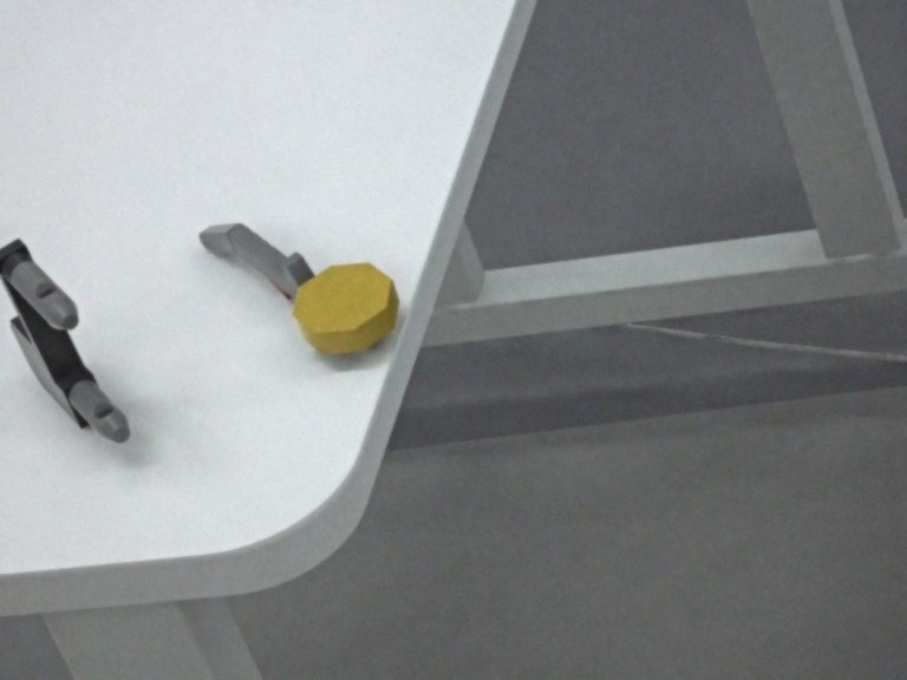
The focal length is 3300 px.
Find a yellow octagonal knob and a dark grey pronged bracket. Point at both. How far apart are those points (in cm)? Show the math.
Yellow octagonal knob: pixel (361, 291), depth ≈ 93.7 cm
Dark grey pronged bracket: pixel (58, 363), depth ≈ 94.7 cm
Offset across the image ≈ 9.0 cm
Depth offset = 94.7 − 93.7 = 1.0 cm
Total distance = √(offset across the image² + depth offset²) = √(9.0² + 1.0²) = 9.1 cm
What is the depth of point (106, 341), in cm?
98.5
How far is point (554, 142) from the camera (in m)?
2.493
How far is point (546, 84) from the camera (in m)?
2.561
